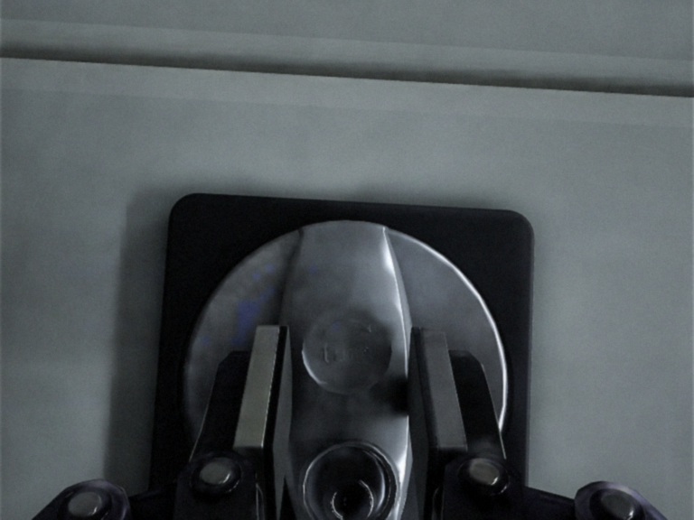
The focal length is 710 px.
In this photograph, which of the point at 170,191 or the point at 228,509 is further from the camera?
the point at 170,191

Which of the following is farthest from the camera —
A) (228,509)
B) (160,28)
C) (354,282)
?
(160,28)

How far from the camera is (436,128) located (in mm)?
176

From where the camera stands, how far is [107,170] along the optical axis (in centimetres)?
17.3

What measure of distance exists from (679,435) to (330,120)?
11.3 centimetres

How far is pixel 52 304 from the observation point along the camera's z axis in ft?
0.556

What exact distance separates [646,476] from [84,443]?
0.132m

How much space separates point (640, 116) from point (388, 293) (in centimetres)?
7.9

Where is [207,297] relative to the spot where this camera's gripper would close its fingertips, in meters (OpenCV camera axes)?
(-0.033, -0.013, 0.014)

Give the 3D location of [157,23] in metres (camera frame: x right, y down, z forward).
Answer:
(-0.051, -0.063, 0.191)

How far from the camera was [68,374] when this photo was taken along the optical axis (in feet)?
0.551

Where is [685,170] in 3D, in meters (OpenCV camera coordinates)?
(0.083, -0.022, 0.176)

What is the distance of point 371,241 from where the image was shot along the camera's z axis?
16.3cm

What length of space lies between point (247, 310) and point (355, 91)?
0.060 meters

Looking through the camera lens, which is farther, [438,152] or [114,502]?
[438,152]

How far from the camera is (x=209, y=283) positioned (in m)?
0.166

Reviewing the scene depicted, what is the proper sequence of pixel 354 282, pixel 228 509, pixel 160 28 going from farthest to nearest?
pixel 160 28 > pixel 354 282 > pixel 228 509

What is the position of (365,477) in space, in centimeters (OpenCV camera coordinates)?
(0.4, 4.6, 15.2)

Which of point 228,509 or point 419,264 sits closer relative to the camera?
point 228,509

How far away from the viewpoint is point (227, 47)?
7.49 inches

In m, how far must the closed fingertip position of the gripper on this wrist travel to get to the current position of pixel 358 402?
0.009

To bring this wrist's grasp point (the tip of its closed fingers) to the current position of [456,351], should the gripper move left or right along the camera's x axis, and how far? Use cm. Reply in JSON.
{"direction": "right", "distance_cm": 2.2}

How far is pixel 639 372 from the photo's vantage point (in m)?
0.171

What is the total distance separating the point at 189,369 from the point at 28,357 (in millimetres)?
39

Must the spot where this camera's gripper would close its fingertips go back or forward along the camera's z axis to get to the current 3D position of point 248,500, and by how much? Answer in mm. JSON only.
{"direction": "back", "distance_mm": 49}

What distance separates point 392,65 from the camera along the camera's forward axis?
0.191 metres

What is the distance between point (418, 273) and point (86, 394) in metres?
0.083
